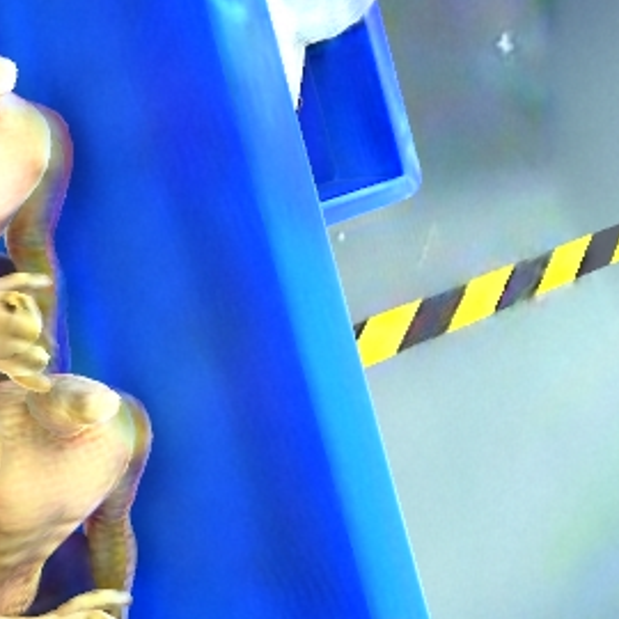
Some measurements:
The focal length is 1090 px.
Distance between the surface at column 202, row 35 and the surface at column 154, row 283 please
~0.08 metres
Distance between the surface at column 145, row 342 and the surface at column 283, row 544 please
~0.07 metres
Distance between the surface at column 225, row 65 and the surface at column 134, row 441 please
~0.12 metres
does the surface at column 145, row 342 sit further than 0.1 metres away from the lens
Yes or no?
yes
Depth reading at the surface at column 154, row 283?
~0.32 metres
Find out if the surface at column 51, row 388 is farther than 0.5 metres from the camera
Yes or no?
no
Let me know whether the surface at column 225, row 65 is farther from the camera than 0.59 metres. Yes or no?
no
